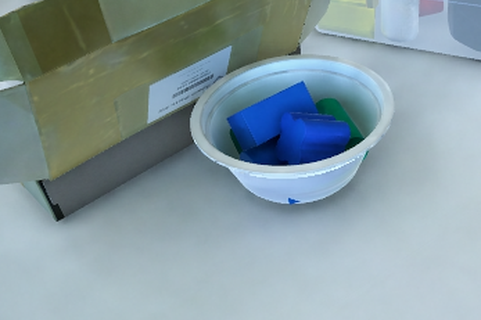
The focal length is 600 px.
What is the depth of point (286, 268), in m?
0.409
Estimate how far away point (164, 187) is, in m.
0.481
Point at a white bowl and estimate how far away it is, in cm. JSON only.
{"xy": [368, 104], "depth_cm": 47.9}
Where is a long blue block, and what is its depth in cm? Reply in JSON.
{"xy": [254, 130], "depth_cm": 44.1}
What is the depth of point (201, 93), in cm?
49.3
